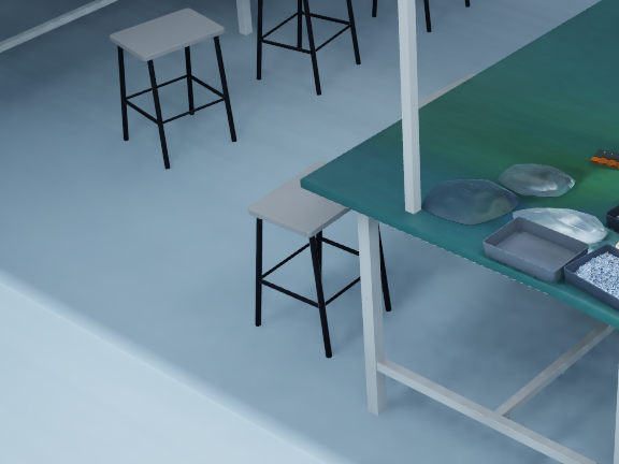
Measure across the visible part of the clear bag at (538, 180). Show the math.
Actual size ≈ 20.0 cm
Opposite edges: (498, 178), (574, 182)
Size in the image = sqrt((574 - 498)^2 + (182 - 178)^2) = 76 px
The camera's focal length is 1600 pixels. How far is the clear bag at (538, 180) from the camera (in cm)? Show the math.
Distance from the camera = focal length * actual size / size in the image = 1600 * 20.0 / 76 = 421.1 cm
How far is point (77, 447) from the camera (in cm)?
448.9
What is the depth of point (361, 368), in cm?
475.5
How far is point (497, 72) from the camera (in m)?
4.740
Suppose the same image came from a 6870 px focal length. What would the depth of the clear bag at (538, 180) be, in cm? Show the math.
Distance from the camera = focal length * actual size / size in the image = 6870 * 20.0 / 76 = 1807.9 cm
